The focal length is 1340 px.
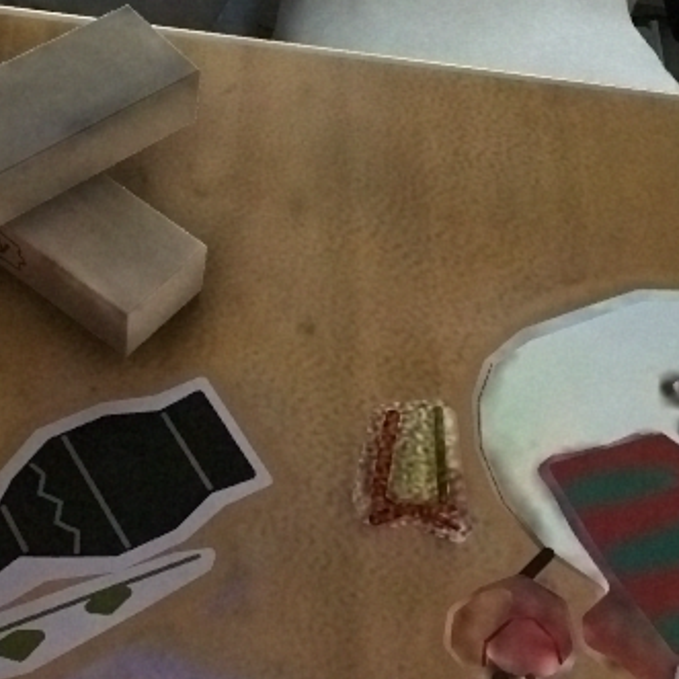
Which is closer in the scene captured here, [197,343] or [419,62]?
[197,343]

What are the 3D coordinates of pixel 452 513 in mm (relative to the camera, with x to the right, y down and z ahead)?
(22, 34, 264)

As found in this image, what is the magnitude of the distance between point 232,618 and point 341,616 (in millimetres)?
20

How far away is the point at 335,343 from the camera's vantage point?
0.932 feet

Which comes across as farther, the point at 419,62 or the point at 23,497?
the point at 419,62

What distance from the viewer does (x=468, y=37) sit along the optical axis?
3.212 feet

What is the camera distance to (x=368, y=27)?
1.025 meters

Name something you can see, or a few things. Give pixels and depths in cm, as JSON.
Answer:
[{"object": "wooden plank toy", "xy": [103, 238], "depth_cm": 27.1}]

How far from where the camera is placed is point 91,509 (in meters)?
0.252

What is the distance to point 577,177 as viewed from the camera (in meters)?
0.325

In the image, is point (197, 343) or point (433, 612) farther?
point (197, 343)

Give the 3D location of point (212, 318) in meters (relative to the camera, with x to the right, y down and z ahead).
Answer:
(-0.027, -0.004, 0.283)

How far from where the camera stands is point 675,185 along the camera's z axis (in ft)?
1.078

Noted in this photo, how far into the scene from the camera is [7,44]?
319mm

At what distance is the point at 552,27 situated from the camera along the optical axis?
3.176 ft

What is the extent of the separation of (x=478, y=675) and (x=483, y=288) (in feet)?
0.301

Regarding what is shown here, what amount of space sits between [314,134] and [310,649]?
129 mm

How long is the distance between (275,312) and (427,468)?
0.156 feet
